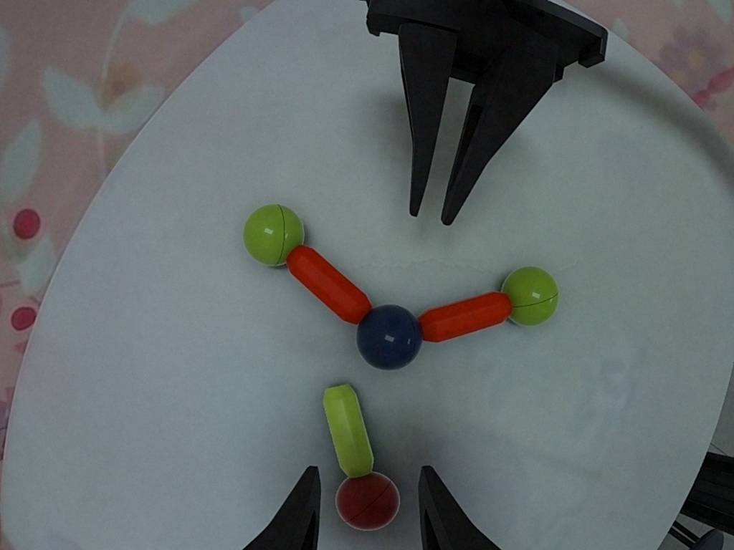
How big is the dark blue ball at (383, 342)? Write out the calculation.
Actual size: about 3.3 cm
Edge pixels: (365, 361), (413, 313)
Apparent size = sqrt((413 - 365)^2 + (361 - 313)^2) = 68 px
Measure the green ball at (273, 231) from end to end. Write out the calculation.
Actual size: about 3.4 cm
Edge pixels: (251, 257), (293, 210)
Apparent size = sqrt((293 - 251)^2 + (257 - 210)^2) = 63 px
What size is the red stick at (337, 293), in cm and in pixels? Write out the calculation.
Actual size: about 5.1 cm
Edge pixels: (290, 251), (364, 316)
Apparent size = sqrt((364 - 290)^2 + (316 - 251)^2) = 98 px
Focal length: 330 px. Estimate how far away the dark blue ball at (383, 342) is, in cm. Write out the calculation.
Depth = focal length * actual size / apparent size = 330 * 3.3 / 68 = 16.0 cm
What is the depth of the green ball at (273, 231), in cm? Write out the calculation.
Depth = focal length * actual size / apparent size = 330 * 3.4 / 63 = 17.8 cm
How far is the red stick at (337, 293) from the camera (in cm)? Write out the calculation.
Depth = focal length * actual size / apparent size = 330 * 5.1 / 98 = 17.2 cm
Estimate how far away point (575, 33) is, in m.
0.09
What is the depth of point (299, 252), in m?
0.17
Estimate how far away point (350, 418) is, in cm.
15.9
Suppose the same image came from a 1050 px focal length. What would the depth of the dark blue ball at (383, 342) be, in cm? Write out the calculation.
Depth = focal length * actual size / apparent size = 1050 * 3.3 / 68 = 51.0 cm
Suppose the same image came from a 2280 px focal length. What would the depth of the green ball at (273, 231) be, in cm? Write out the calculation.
Depth = focal length * actual size / apparent size = 2280 * 3.4 / 63 = 123.0 cm
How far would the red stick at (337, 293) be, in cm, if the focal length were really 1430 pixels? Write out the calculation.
Depth = focal length * actual size / apparent size = 1430 * 5.1 / 98 = 74.4 cm
